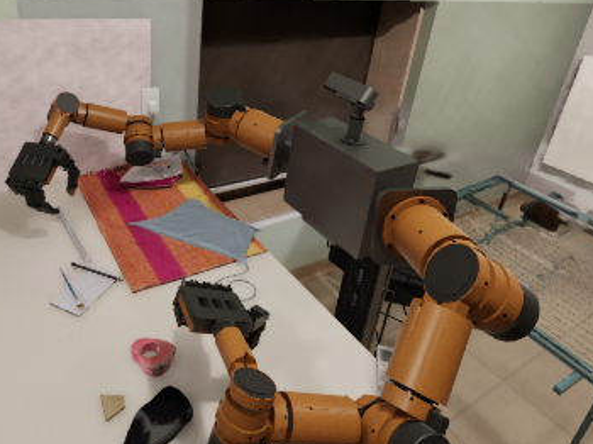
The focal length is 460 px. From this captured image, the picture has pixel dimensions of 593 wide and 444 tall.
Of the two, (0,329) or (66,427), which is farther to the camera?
(0,329)

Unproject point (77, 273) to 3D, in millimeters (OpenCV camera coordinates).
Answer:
(-642, 145, 1323)

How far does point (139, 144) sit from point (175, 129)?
0.435 ft

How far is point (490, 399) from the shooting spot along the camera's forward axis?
2.530 m

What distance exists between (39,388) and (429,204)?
97.3 cm

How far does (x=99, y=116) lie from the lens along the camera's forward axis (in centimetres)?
146.5

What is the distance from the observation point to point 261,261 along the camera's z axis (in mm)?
1504

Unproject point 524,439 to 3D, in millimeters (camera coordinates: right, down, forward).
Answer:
(1000, 944, 2376)

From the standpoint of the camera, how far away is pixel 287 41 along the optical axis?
2.505 meters

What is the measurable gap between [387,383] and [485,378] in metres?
1.989

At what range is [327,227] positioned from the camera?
1.346 m

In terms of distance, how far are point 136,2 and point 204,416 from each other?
1349 millimetres

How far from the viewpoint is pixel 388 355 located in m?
1.246

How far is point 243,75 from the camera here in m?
2.442

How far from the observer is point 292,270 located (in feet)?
9.673

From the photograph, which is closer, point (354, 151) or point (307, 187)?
point (354, 151)

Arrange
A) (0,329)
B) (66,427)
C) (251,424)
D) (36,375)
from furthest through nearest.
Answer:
1. (0,329)
2. (36,375)
3. (66,427)
4. (251,424)
